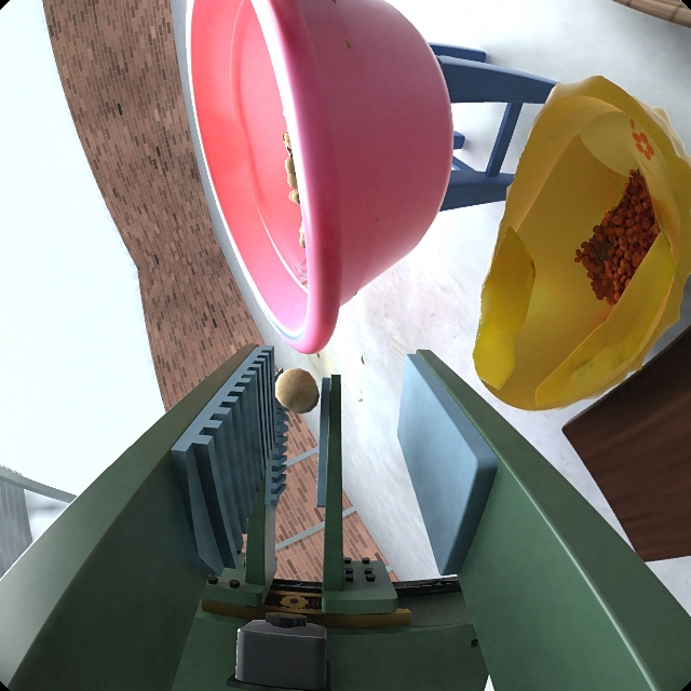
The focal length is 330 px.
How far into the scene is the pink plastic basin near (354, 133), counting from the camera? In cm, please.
14.3 centimeters
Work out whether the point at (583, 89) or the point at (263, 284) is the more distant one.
The point at (263, 284)
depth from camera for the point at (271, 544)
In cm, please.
11.0 centimeters
